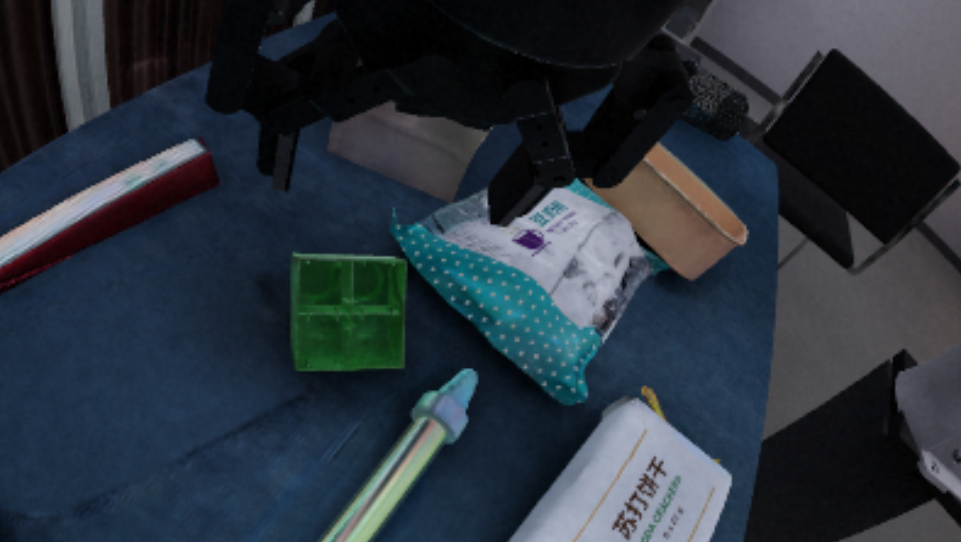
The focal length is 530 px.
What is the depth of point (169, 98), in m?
0.382
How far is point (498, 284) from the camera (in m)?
0.345
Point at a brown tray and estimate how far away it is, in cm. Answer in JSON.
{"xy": [681, 230], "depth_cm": 42.5}
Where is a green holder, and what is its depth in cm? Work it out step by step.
Location: (330, 328)
Edge pixels: (348, 256), (348, 370)
Size in the image = 370 − 256 = 114 px
Real size ≈ 6.4 cm
Depth = focal length × real size ÷ size in the image = 530 × 6.4 ÷ 114 = 29.8 cm
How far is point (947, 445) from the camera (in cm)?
40.3
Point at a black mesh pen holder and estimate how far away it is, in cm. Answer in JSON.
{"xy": [737, 118], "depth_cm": 69.0}
